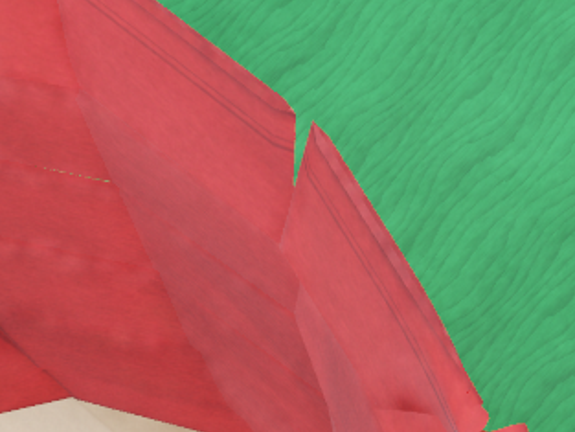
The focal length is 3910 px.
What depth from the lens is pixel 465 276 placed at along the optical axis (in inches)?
57.46

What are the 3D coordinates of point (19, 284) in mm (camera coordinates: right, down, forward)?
(-91, 23, 1325)

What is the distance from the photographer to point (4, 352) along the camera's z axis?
1408 millimetres

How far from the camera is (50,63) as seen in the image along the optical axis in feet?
3.654

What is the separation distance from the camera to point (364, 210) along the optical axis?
1.025m

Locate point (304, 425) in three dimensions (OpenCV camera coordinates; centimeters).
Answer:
(0.6, 7.0, 130.9)

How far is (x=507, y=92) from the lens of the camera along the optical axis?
1484 mm

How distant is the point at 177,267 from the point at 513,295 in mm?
249

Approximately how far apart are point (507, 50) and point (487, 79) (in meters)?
0.014

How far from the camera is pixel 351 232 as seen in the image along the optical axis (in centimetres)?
103.7

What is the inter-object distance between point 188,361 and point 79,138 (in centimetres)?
21.4

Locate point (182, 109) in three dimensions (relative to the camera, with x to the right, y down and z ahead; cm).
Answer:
(-2.9, -2.9, 108.0)

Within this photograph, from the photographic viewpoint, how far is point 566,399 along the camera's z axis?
1.440 metres

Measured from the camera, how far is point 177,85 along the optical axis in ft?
3.517

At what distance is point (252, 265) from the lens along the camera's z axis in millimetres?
1154
